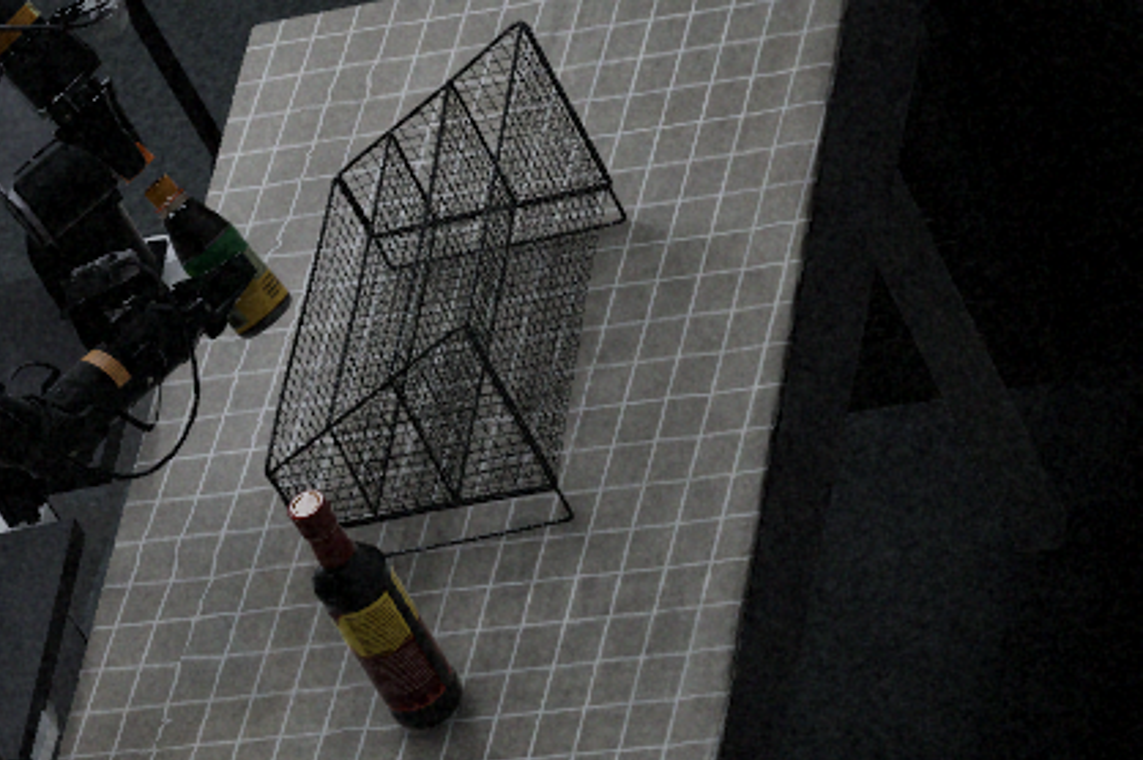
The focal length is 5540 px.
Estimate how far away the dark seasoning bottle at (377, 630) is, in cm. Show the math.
Real size ≈ 6.1 cm
Opposite edges: (350, 648), (415, 607)
Size in the image = √((415 − 350)² + (648 − 607)²) = 77 px
Depth = focal length × real size / size in the image = 5540 × 6.1 / 77 = 438.9 cm
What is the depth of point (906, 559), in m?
5.430
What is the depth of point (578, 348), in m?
4.601
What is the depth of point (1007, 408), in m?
5.250
